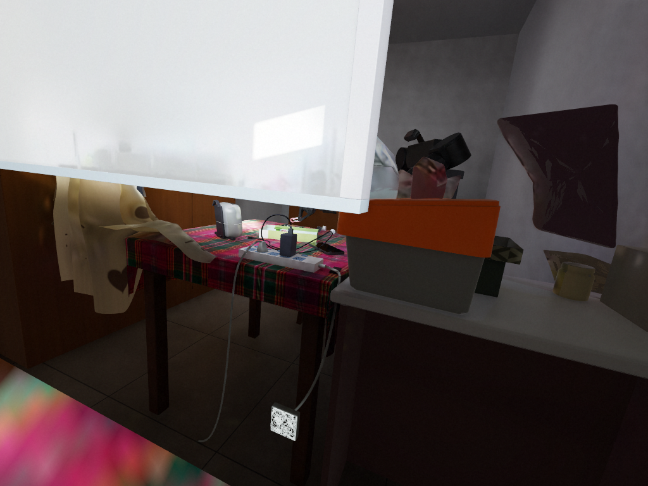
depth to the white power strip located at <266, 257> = 86.5 cm
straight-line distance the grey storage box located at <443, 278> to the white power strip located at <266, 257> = 50.5 cm
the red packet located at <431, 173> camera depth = 67.3 cm
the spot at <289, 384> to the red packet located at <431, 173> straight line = 123.5 cm
